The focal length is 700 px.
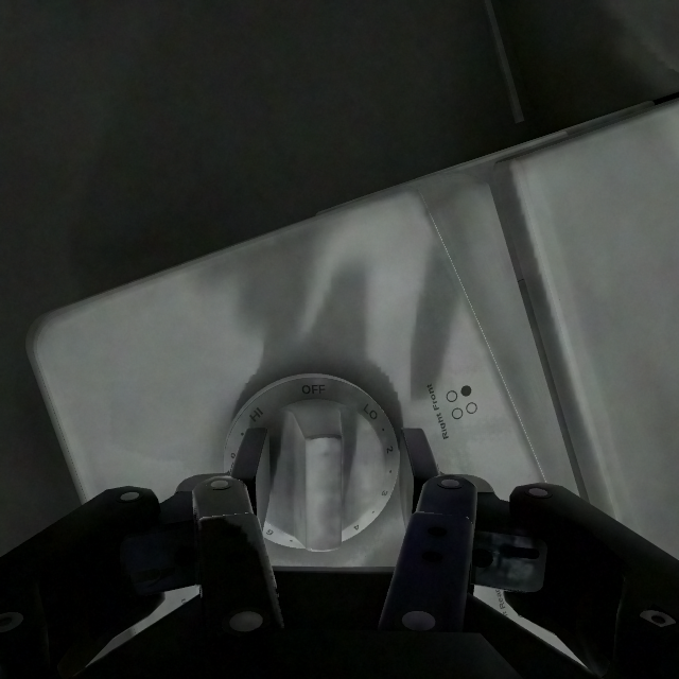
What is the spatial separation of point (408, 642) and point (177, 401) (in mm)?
150

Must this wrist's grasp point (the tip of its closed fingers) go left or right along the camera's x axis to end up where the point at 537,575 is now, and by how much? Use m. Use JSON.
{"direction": "right", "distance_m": 0.043}

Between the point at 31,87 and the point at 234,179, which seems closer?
the point at 31,87

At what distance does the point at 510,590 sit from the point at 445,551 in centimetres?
4.0

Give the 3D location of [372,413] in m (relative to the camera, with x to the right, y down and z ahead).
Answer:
(0.010, 0.022, 0.210)

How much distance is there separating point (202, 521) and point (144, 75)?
223 millimetres

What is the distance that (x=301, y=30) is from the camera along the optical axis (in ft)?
1.054

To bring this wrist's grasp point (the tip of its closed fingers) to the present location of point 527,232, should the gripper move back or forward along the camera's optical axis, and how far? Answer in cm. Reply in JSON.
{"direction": "forward", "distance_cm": 5.8}

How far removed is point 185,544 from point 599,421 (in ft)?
0.602

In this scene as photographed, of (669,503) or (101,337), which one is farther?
(669,503)

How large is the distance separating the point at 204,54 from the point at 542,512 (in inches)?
9.69

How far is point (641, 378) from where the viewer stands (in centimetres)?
28.2

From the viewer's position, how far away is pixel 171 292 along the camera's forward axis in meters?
0.205

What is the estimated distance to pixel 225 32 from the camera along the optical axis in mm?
307

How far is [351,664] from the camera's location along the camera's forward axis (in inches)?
2.61

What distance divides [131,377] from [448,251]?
10.4 centimetres

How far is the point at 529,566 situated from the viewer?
0.149 m

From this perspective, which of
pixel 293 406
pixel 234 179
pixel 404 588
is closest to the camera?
pixel 404 588

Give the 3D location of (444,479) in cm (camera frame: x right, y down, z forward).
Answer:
(2.4, 3.2, 16.0)

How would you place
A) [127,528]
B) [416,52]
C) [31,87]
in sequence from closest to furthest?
1. [127,528]
2. [31,87]
3. [416,52]

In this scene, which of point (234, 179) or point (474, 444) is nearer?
point (474, 444)

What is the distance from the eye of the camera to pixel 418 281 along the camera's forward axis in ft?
0.710

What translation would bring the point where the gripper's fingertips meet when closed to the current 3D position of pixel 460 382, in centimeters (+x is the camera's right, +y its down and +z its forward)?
(4.0, -2.1, 1.7)

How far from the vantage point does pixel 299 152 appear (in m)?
0.321

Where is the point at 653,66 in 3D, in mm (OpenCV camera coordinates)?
(134, -117, 300)

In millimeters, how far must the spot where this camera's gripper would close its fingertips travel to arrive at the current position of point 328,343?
35

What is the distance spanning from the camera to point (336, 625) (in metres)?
0.112
